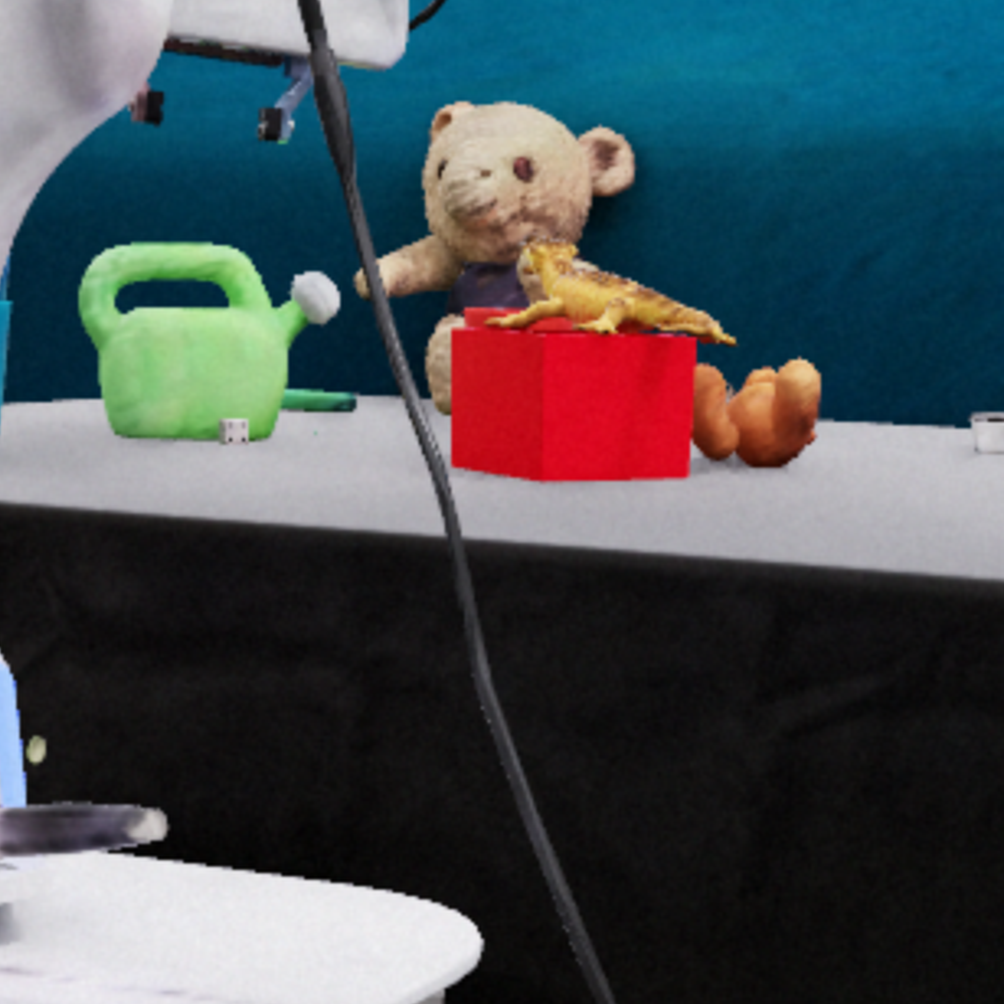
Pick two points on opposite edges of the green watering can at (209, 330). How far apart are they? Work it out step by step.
Actual span ≈ 12.4 cm
Endpoints: (209, 245), (209, 440)
Span in pixels = 440 - 245 = 195 px
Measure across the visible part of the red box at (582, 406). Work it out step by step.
Actual span ≈ 13.9 cm
Endpoints: (451, 402), (692, 411)
Span in pixels = √((692 - 451)² + (411 - 402)²) = 241 px
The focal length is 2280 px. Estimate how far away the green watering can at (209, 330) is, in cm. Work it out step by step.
Depth = focal length × actual span / span in pixels = 2280 × 12.4 / 195 = 145.0 cm
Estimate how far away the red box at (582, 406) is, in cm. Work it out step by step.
Depth = focal length × actual span / span in pixels = 2280 × 13.9 / 241 = 131.5 cm
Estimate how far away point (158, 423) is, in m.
1.438
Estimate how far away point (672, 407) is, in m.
1.276
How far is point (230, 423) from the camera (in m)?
1.421
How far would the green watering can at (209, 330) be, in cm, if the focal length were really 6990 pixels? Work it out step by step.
Depth = focal length × actual span / span in pixels = 6990 × 12.4 / 195 = 444.5 cm
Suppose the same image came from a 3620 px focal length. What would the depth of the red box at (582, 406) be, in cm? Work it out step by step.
Depth = focal length × actual span / span in pixels = 3620 × 13.9 / 241 = 208.8 cm
